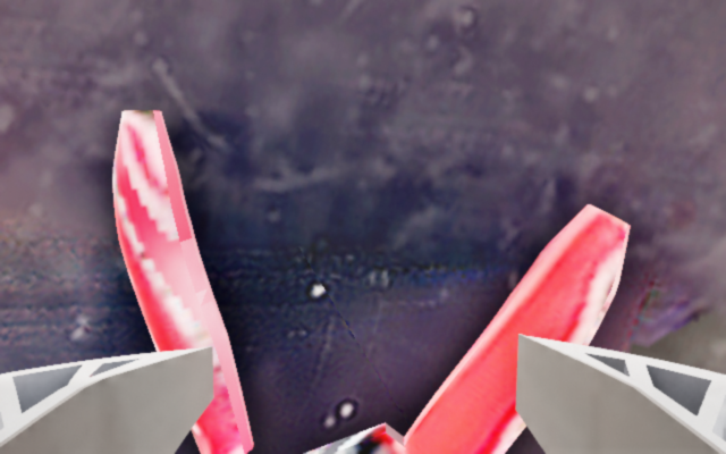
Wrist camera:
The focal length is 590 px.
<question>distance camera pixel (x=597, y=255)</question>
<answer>Roughly 12.4 cm.</answer>
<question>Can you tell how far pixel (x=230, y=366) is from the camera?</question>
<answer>Roughly 13.1 cm.</answer>
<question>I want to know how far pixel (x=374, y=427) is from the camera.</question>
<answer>Roughly 13.8 cm.</answer>
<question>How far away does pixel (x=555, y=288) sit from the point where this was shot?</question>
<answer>Roughly 12.5 cm.</answer>
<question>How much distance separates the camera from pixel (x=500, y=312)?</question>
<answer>Roughly 13.1 cm.</answer>
